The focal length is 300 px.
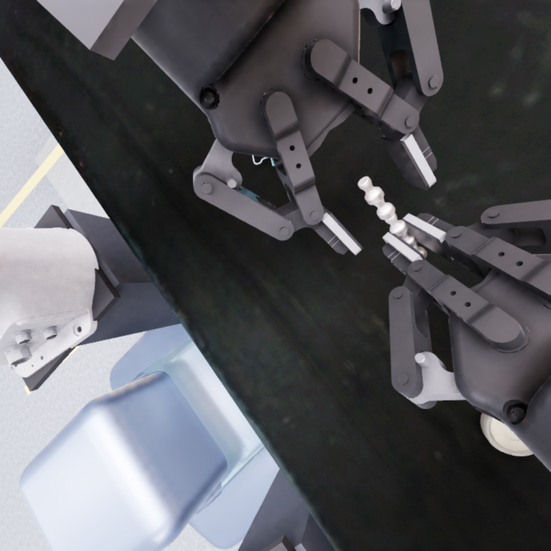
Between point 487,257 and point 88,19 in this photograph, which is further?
point 487,257

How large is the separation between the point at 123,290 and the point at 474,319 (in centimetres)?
40.9

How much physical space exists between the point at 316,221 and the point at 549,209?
0.353 feet

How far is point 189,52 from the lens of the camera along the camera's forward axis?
0.354ft

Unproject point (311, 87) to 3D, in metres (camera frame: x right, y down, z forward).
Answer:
(0.016, -0.085, 0.137)

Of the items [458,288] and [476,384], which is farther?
[458,288]

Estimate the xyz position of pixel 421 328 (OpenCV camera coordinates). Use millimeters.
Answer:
(82, 30, 170)

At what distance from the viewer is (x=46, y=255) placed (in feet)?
1.145

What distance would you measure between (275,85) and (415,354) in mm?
140

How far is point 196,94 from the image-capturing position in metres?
0.125

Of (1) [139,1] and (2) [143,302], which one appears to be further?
(2) [143,302]

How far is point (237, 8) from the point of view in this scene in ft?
0.319

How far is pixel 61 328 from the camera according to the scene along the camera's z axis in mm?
397

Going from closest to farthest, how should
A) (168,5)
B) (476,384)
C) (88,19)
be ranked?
(88,19), (168,5), (476,384)

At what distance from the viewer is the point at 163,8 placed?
99 millimetres

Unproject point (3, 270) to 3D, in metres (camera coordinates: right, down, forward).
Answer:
(-0.277, -0.005, 0.307)

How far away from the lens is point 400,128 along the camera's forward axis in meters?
0.155

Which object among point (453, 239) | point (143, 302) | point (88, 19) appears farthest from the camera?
point (143, 302)

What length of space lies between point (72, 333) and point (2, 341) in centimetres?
6.9

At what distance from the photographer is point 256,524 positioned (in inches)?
17.12

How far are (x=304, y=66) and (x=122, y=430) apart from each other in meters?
0.451

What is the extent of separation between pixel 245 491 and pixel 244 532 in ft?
0.438

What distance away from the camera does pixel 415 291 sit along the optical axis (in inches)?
6.62
